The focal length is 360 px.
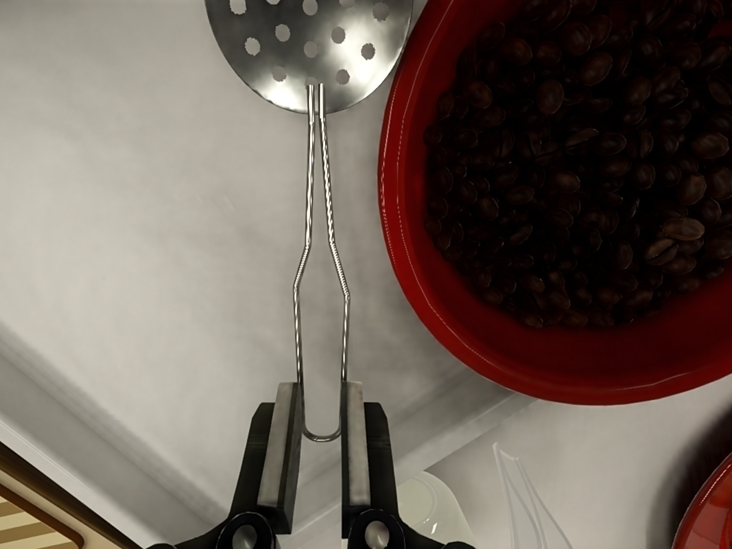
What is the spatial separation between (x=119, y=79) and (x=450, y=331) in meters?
0.162

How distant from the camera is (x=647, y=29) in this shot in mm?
133

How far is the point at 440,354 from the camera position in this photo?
190mm

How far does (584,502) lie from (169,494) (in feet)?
0.813

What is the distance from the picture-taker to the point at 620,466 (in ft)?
0.747

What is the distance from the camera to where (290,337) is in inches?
7.10

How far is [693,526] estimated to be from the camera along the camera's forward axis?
213 millimetres

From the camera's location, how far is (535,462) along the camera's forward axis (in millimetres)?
222

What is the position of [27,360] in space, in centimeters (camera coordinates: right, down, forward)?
(-17.2, 4.4, 17.2)

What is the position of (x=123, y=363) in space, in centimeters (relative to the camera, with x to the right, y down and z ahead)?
(-12.4, 4.6, 17.7)

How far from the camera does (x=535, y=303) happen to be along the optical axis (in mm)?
155

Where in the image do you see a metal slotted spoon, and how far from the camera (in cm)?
(233, 45), 8.7 cm

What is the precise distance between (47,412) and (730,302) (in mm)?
299

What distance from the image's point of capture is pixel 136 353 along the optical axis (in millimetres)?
176

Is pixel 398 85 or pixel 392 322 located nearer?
pixel 398 85

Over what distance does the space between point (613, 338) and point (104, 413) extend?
24.5cm

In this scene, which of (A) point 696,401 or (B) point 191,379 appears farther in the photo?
(A) point 696,401
